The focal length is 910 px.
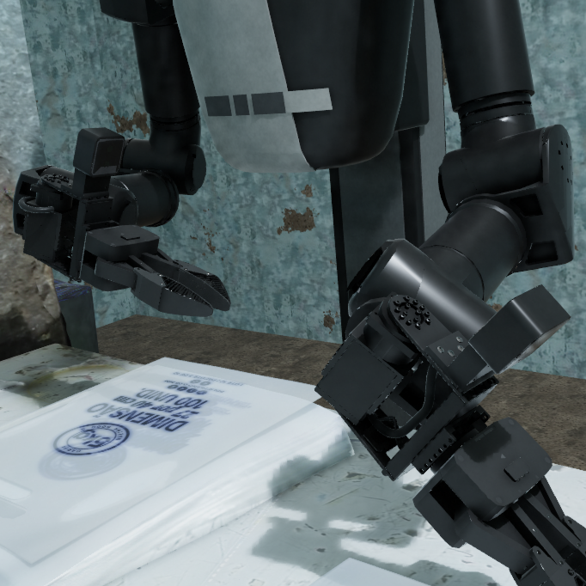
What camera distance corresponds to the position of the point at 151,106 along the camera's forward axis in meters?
1.328

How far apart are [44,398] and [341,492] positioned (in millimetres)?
495

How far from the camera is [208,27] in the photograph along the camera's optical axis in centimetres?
107.4

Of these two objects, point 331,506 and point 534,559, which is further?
point 331,506

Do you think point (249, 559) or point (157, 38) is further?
point (157, 38)

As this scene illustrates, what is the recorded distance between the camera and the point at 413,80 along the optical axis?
1181 mm

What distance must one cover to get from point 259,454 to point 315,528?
0.379 feet

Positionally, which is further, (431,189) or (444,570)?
(431,189)

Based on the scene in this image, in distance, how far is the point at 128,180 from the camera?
1211 mm

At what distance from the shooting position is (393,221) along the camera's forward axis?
1274mm

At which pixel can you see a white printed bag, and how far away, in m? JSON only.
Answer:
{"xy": [76, 442], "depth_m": 0.926}

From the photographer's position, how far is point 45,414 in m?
1.009

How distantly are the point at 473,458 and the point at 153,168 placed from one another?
0.852m

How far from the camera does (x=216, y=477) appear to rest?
827mm

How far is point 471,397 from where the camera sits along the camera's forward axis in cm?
58.4

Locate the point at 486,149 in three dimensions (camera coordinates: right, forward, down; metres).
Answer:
(0.189, 0.891, -0.139)

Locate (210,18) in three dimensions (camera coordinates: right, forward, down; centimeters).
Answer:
(-9.5, 106.5, -31.9)

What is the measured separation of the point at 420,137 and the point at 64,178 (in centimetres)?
48.1
